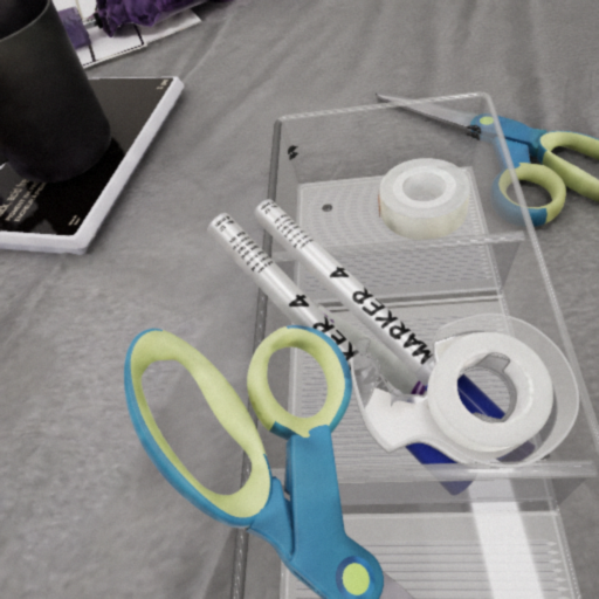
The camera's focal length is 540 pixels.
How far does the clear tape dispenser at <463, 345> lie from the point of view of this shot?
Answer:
0.209 metres
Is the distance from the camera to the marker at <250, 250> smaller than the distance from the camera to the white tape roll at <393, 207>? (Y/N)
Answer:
Y
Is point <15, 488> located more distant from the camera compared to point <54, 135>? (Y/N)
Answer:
N
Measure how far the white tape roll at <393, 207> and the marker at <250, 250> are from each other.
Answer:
0.111 metres
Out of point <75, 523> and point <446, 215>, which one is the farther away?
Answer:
point <446, 215>
